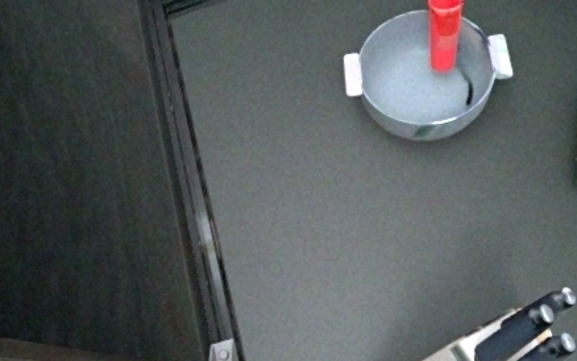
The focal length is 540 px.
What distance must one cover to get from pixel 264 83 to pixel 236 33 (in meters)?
0.075

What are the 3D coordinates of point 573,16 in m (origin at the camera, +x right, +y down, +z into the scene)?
(0.276, -0.159, 0.524)

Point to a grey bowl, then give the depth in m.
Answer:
(402, 70), 0.532 m

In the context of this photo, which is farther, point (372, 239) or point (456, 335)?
point (372, 239)

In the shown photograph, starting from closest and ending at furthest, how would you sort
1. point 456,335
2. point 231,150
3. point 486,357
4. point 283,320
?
point 486,357 < point 456,335 < point 283,320 < point 231,150

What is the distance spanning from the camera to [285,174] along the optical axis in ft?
1.694

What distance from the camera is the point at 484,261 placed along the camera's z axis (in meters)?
0.454

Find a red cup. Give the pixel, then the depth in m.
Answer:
(443,3), 0.476 m

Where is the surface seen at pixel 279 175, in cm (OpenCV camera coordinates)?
(-0.8, -0.4, 51.7)

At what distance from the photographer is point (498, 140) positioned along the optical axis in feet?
1.610

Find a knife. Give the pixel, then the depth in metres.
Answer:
(527, 326), 0.271 metres

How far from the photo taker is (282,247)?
49.0 cm

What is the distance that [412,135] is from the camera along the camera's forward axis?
473 millimetres

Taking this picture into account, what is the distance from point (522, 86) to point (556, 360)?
30.9cm

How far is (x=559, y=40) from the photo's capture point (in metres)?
0.517

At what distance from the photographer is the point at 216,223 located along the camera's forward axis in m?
0.510

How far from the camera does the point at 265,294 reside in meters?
0.476

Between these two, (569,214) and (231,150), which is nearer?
(569,214)

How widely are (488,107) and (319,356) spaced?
0.273 m

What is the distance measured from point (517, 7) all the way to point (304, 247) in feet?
1.049
